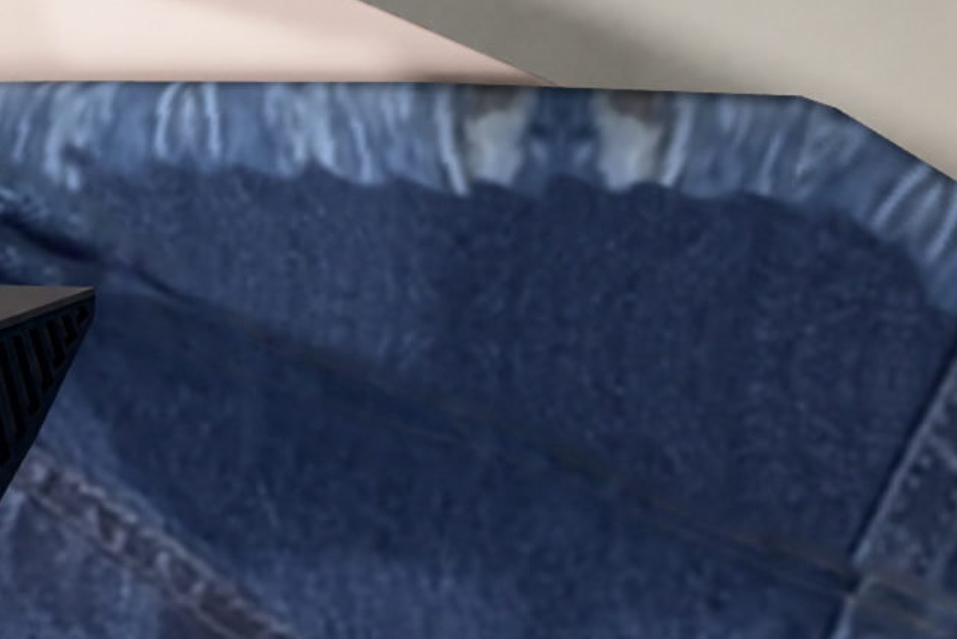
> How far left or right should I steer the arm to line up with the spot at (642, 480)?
3.6 inches to the right
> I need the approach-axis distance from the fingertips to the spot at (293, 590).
about 0.5 inches
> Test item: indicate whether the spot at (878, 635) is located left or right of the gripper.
right
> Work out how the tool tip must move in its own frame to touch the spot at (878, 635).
5.0 inches to the right, then 3.0 inches down, then 0.3 inches forward
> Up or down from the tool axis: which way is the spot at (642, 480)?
down
